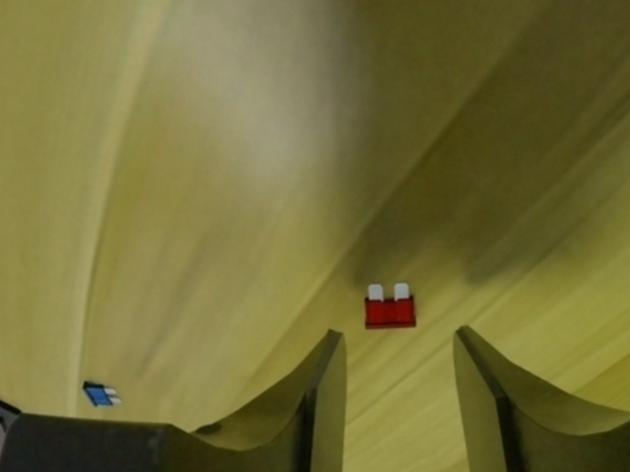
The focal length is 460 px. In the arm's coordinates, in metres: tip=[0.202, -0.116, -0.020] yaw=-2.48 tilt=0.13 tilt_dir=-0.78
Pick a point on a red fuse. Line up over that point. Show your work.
Red fuse: at (397, 314)
Spot straight below the gripper: (394, 273)
Error right in the picture ≈ 0.001 m
Error up in the picture ≈ -0.017 m
Picture right, in the arm's axes = (cos(yaw), sin(yaw)) = (cos(-2.48), sin(-2.48)) = (-0.789, -0.614)
Picture up, in the arm's axes = (-sin(yaw), cos(yaw)) = (0.614, -0.789)
Move = error right × picture right + error up × picture up = 0.001 × (-0.789, -0.614) + (-0.017) × (0.614, -0.789) = (-0.011, 0.013) m
Target = tip + move = (0.202, -0.116) + (-0.011, 0.013) = (0.191, -0.103) m
Distance to move = √((-0.011)² + 0.013²) = 0.017 m
Lined up already (within 0.02 m)? 0.017 < 0.02, so yes
